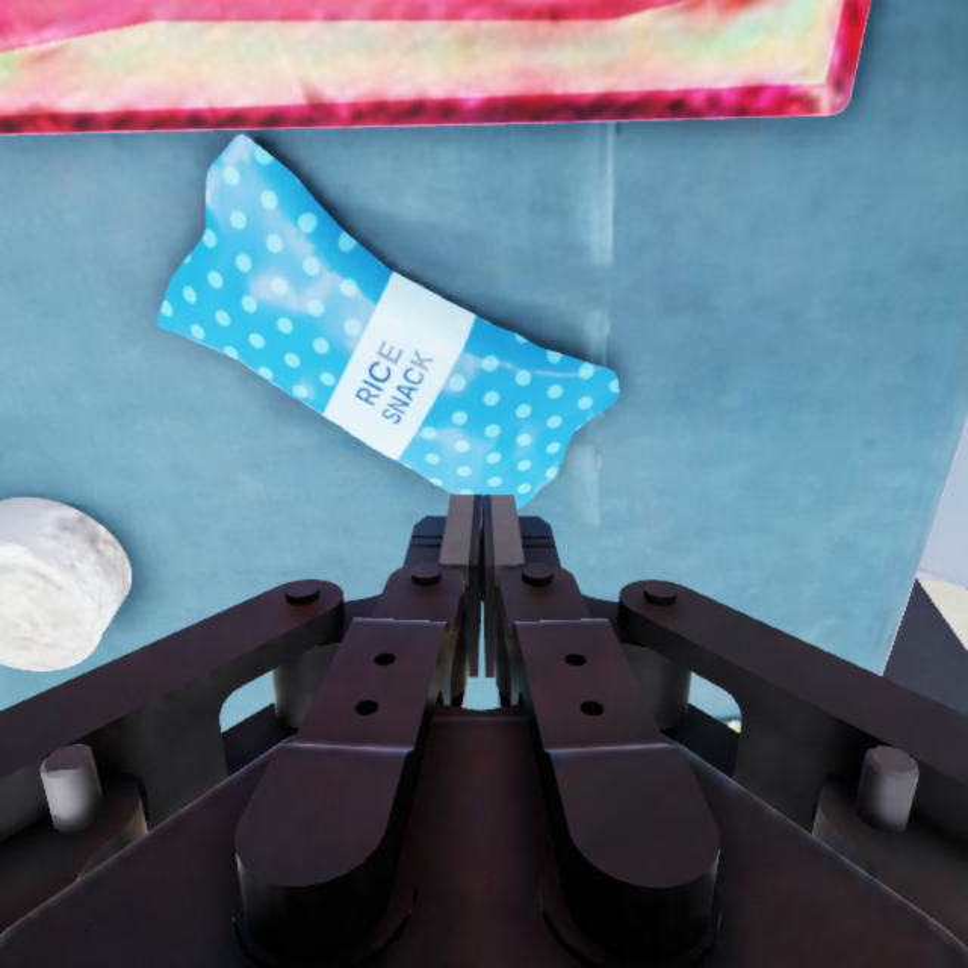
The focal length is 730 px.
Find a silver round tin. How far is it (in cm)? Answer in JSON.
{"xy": [94, 569], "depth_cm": 25.3}
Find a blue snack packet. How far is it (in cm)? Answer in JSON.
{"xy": [418, 345], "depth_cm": 20.6}
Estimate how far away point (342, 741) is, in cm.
7.2
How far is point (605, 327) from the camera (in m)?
0.22
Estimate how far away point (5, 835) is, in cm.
7.5
